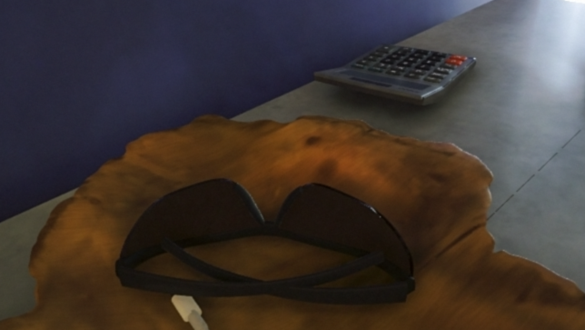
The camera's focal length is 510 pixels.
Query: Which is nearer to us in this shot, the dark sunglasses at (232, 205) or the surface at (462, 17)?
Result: the dark sunglasses at (232, 205)
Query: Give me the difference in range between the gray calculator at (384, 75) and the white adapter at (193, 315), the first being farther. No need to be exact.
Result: approx. 22 centimeters
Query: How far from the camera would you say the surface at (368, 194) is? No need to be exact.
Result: approx. 29 centimeters
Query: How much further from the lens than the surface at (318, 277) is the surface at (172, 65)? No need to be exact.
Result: approx. 18 centimeters
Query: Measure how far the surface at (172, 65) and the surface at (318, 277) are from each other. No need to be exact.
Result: approx. 25 centimeters
